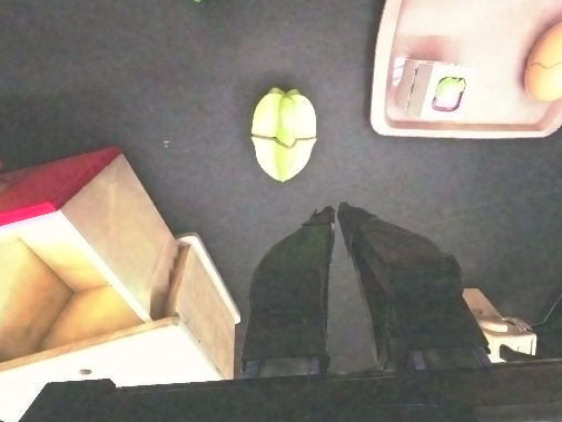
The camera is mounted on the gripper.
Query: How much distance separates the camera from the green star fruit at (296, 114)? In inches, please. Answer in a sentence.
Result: From the viewpoint of this photo, the green star fruit at (296, 114) is 8.1 inches away.
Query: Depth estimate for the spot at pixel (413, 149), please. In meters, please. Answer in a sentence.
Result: Along the camera's viewing axis, the spot at pixel (413, 149) is 0.264 meters out.
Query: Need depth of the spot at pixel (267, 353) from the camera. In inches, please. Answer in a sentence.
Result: The estimated depth of the spot at pixel (267, 353) from the camera is 2.6 inches.
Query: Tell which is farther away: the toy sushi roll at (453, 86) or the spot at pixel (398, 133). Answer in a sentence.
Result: Of the toy sushi roll at (453, 86) and the spot at pixel (398, 133), the more remote from the camera is the spot at pixel (398, 133).
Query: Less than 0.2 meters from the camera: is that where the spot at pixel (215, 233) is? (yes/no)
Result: no
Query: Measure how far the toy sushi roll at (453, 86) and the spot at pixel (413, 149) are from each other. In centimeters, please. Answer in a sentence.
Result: From the toy sushi roll at (453, 86) to the spot at pixel (413, 149) it is 8.2 centimeters.
